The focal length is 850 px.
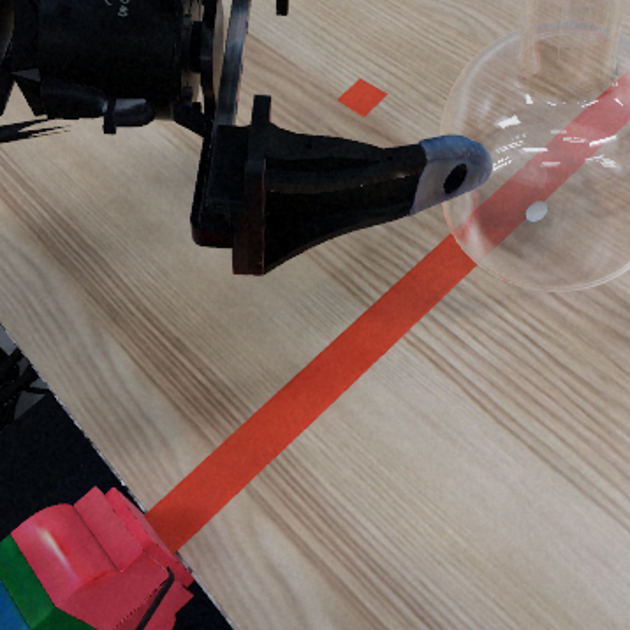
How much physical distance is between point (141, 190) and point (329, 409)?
0.155 m

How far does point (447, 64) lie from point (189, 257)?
0.560 feet

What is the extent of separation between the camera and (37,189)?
1.435 ft

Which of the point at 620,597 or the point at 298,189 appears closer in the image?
the point at 298,189

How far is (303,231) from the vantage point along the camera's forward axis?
0.914ft

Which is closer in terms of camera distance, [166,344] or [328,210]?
[328,210]

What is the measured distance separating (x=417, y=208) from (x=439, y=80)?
0.178 m

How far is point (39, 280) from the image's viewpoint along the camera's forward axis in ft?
1.340

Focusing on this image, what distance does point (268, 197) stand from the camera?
26.6 centimetres

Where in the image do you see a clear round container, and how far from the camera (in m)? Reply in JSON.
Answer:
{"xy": [574, 212], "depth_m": 0.301}

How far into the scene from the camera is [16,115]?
0.467 metres

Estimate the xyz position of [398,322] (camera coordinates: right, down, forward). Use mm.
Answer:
(36, 2, 367)

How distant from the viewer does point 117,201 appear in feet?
1.394

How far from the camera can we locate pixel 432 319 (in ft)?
1.199

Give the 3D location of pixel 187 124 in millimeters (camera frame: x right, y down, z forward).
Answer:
(-43, -65, 280)

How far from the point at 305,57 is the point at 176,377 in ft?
0.640

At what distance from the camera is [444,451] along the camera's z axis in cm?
33.8
